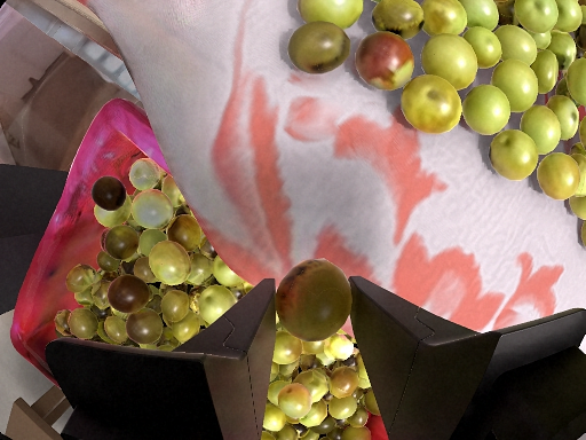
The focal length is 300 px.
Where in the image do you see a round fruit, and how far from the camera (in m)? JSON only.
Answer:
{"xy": [305, 303], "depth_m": 0.090}

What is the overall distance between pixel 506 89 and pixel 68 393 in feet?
0.729

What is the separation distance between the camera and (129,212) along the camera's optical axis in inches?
9.00

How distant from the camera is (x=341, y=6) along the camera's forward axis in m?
0.124

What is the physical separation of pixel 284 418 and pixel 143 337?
16.0 cm

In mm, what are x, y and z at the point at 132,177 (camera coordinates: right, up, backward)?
(-136, 36, -231)

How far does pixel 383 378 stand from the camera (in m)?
0.073

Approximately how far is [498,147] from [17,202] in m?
0.464

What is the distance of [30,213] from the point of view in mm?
269

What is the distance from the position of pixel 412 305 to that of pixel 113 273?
29.3cm

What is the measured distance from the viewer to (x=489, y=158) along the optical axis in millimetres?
157

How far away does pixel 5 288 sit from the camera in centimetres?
24.0

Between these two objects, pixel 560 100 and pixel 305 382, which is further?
pixel 305 382

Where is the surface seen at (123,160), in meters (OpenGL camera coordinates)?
(-0.138, 0.048, -0.217)

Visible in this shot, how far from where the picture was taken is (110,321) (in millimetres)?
233

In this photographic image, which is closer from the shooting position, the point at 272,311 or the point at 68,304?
the point at 272,311

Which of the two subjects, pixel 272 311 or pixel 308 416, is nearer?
pixel 272 311

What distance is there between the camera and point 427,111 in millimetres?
132
